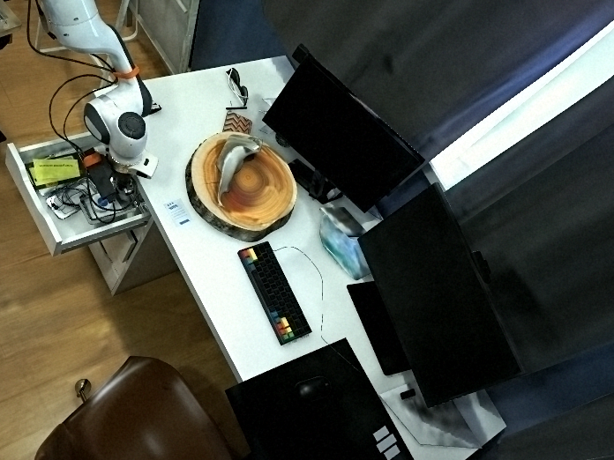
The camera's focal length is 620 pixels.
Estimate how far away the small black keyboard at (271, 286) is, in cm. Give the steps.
Physical size ~ 30.5 cm
Edges: (252, 245), (296, 339)
Size in the image = sqrt((296 - 252)**2 + (339 - 245)**2) = 104 px
Depth = focal length * physical size / size in the image = 620 * 30.5 / 104 = 181.8 cm
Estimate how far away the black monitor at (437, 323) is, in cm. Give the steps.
Physical size ~ 55.3 cm
Edges: (390, 214), (468, 394)
Size in the image = sqrt((468 - 390)**2 + (394 - 214)**2) = 196 px
Depth = focal length * physical size / size in the image = 620 * 55.3 / 196 = 174.9 cm
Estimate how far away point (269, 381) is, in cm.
171.7
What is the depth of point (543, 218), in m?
1.56
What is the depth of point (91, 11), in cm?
138.3
